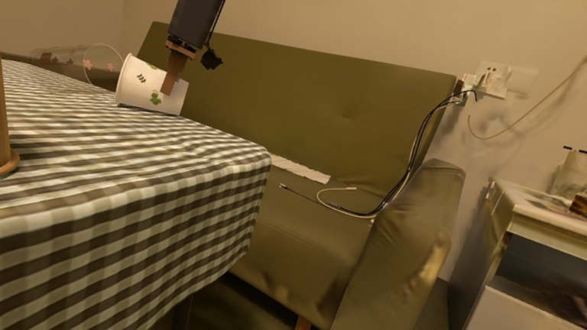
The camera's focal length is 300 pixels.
<question>Tell me how far into the scene the clear cup at (x=42, y=63) sits, measured from the camera.
(A) 87 millimeters
(B) 181 millimeters
(C) 377 millimeters</question>
<answer>C</answer>
<question>Estimate the distance from the camera to pixel (x=118, y=89).
(A) 395 millimeters
(B) 257 millimeters</question>
<answer>A</answer>
<question>What distance separates the white paper cup at (x=141, y=79) from the camera?
(A) 138 millimeters
(B) 197 millimeters
(C) 282 millimeters
(D) 404 millimeters</question>
<answer>D</answer>
